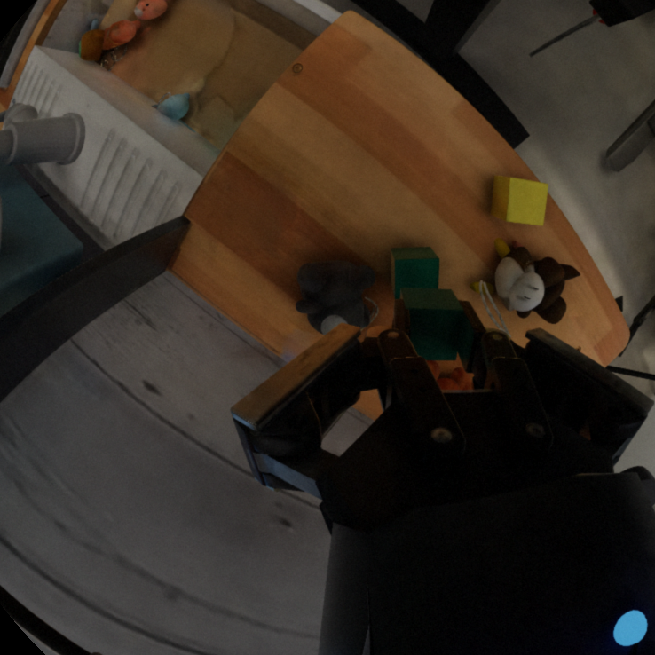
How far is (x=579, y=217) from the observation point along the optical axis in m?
0.650

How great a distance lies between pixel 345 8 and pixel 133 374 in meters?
0.866

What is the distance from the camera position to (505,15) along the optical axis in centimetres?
42.9

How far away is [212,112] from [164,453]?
0.319 metres

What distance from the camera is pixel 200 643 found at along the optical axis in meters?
0.085

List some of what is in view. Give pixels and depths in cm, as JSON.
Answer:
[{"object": "grey plush toy", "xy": [327, 299], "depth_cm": 21.4}, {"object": "yellow block", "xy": [514, 195], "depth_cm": 16.3}]

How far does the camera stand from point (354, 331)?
116 mm

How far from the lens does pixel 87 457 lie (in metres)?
0.117

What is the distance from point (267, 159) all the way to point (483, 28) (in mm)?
776

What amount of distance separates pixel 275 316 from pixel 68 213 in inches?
9.59

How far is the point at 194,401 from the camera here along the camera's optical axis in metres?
0.187

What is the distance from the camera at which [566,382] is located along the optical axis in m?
0.092

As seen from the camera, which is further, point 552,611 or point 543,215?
point 543,215

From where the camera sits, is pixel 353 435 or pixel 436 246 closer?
pixel 436 246

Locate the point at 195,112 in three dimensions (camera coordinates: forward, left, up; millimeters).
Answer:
(275, 152, 230)

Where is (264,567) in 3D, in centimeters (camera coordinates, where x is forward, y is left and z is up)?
(13.5, 3.8, -12.6)

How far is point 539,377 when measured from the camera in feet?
0.352

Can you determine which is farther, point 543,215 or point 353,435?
point 353,435
